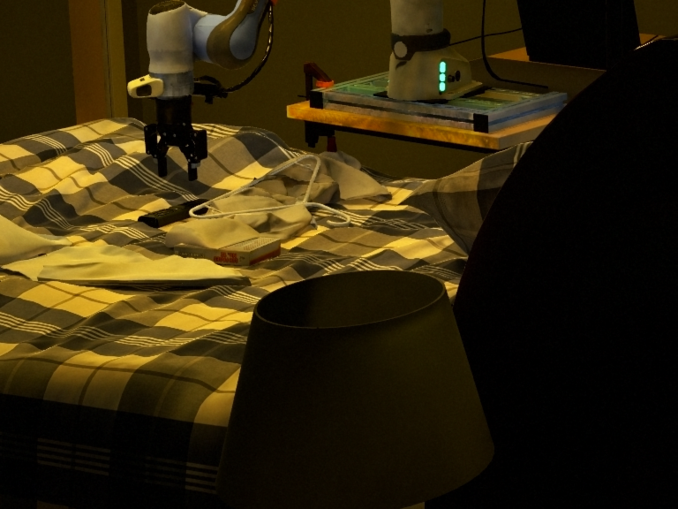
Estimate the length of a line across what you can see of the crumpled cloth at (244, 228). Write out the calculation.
True size ≈ 30.2 cm
Endpoints: (165, 240), (314, 219)
Apparent size = sqrt((314 - 165)^2 + (240 - 219)^2) = 150 px
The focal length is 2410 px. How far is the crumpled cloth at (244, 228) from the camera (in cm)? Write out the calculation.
Distance from the camera = focal length * true size / apparent size = 2410 * 30.2 / 150 = 485.2 cm
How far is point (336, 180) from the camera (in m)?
4.919
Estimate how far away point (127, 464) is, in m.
3.668
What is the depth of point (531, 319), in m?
2.982
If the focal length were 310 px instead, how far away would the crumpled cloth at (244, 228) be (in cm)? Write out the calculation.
Distance from the camera = focal length * true size / apparent size = 310 * 30.2 / 150 = 62.4 cm
